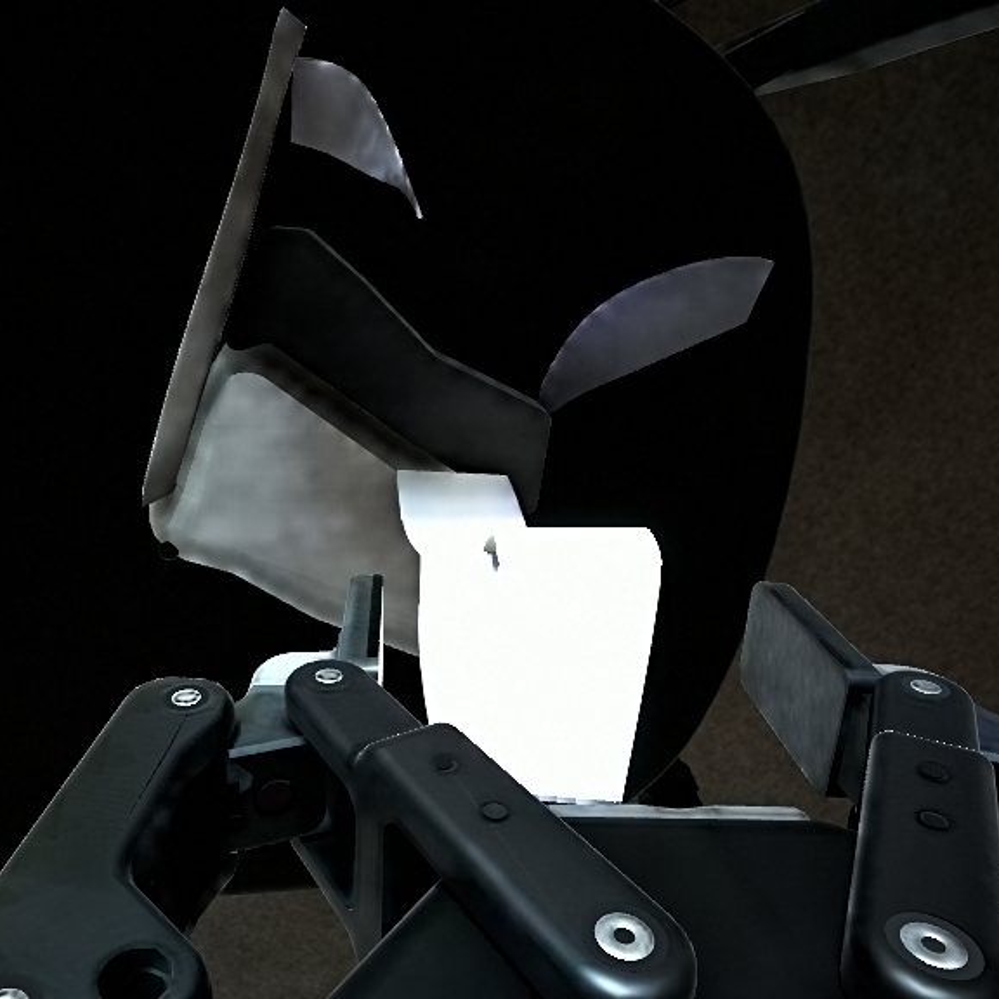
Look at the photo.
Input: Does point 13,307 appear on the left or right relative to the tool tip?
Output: It's left for point 13,307.
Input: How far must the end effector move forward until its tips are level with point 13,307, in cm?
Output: 18.0 centimetres or so.
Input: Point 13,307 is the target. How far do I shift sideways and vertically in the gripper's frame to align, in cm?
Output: Move 18.1 centimetres left and 4.3 centimetres up.
